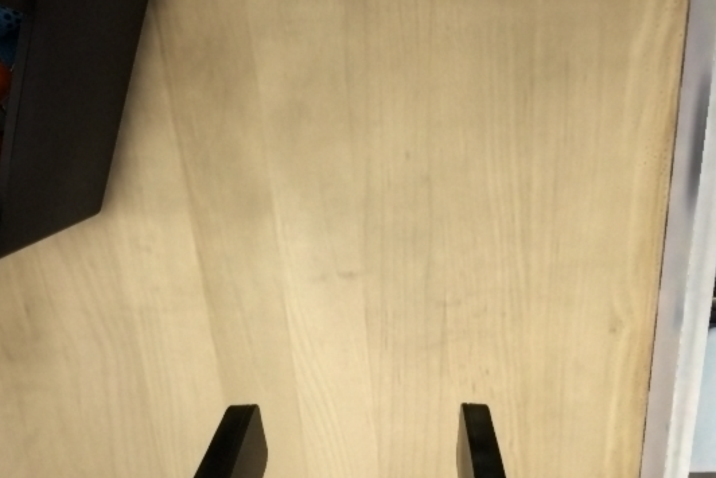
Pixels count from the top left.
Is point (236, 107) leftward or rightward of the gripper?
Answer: Left.
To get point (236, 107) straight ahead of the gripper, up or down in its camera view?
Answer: Up.
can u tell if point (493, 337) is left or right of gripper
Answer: Right.
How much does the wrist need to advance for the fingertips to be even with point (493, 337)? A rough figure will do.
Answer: 0.09 m.
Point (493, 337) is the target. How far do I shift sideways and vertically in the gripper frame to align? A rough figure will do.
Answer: Right 0.06 m, then down 0.05 m.
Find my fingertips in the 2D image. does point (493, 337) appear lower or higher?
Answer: Higher.
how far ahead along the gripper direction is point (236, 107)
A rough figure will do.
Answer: 0.12 m.
